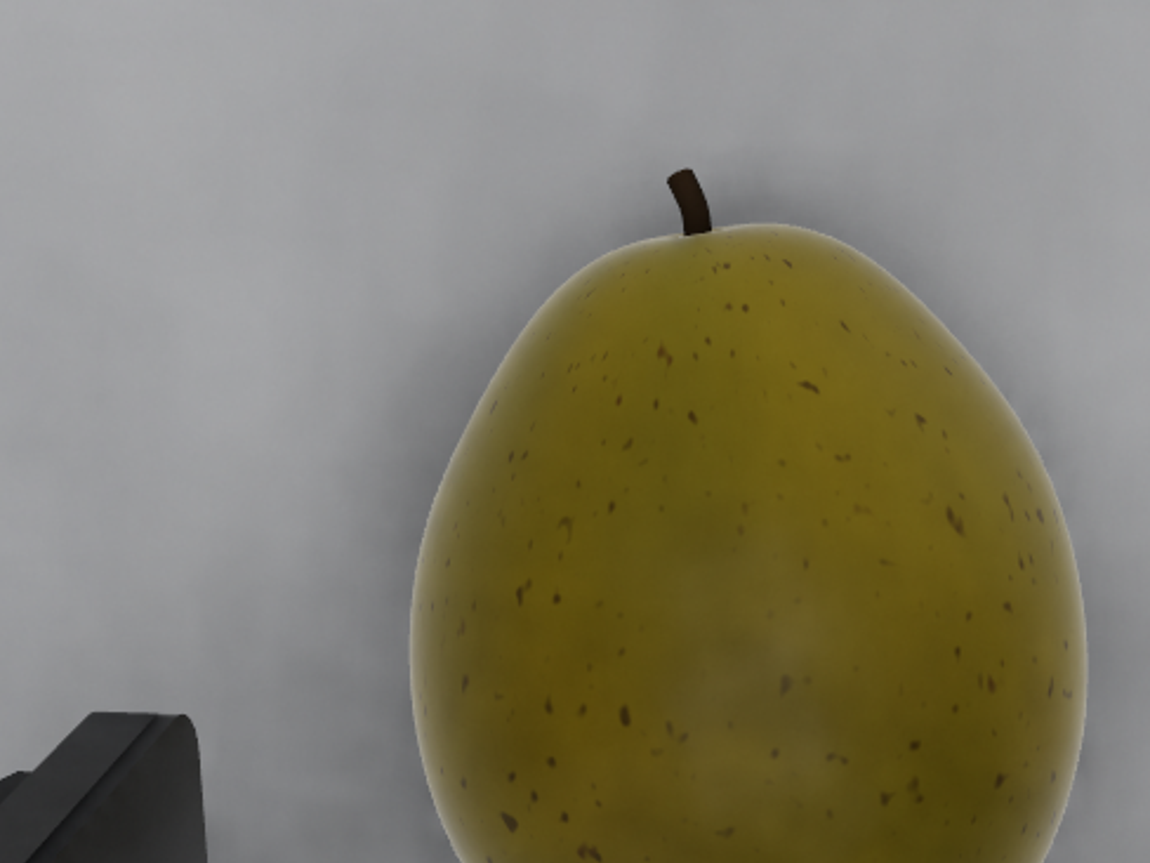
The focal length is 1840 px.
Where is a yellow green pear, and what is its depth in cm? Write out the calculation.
Location: (842, 795)
Edge pixels: (440, 484), (1067, 798)
Size in the image = √((1067 - 440)² + (798 - 484)²) = 701 px
True size ≈ 5.6 cm
Distance = focal length × true size / size in the image = 1840 × 5.6 / 701 = 14.7 cm
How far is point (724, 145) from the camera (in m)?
0.18
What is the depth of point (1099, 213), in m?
0.18
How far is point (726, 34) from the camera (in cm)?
17.2
